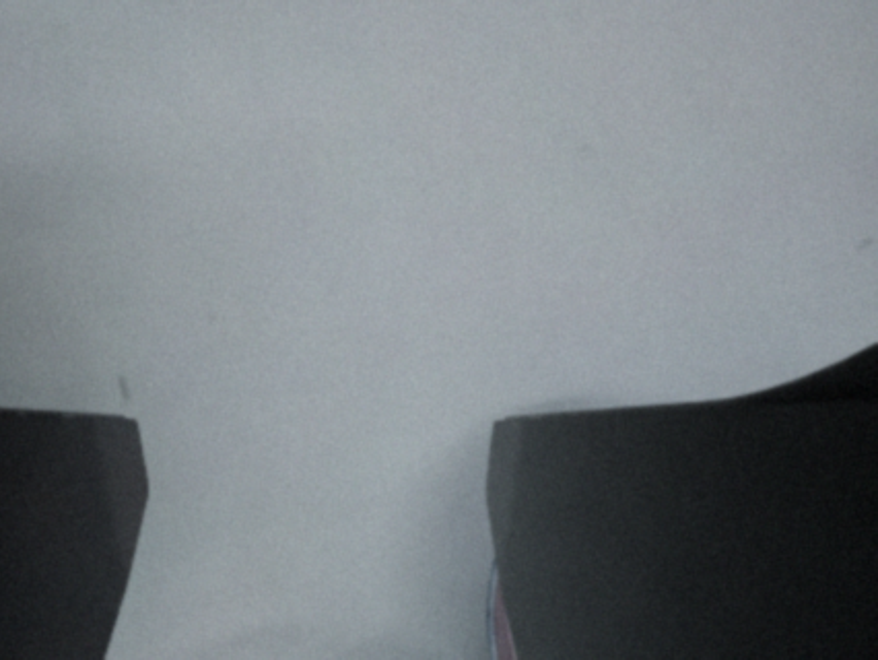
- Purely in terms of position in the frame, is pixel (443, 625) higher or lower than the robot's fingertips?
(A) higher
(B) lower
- (B) lower
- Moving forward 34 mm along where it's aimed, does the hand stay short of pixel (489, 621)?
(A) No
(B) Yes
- (B) Yes
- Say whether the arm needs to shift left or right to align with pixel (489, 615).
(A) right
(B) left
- (A) right
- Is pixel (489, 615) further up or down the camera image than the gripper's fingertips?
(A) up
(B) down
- (B) down
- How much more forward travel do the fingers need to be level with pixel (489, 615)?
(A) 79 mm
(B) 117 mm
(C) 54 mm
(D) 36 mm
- (A) 79 mm
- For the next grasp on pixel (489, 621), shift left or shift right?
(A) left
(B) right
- (B) right
